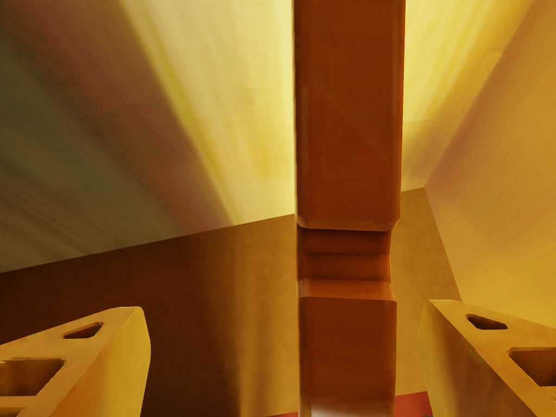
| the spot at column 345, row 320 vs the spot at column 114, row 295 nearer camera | spot at column 345, row 320 |
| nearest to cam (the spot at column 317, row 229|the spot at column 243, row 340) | spot at column 317, row 229 |
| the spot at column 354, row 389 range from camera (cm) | 7.0 |
